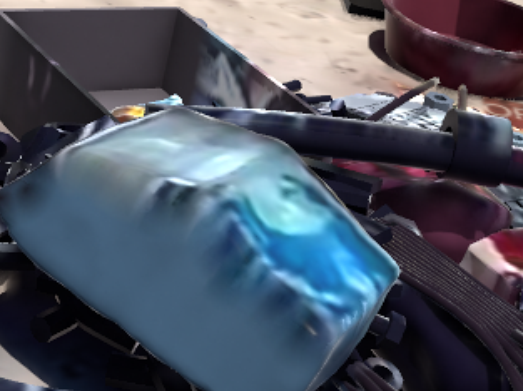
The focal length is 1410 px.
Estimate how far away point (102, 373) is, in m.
0.544
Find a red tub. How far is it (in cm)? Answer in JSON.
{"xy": [477, 39], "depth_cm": 98.3}
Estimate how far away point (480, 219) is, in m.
0.663
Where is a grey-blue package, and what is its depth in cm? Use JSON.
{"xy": [254, 331], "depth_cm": 45.8}
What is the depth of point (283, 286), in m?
0.462
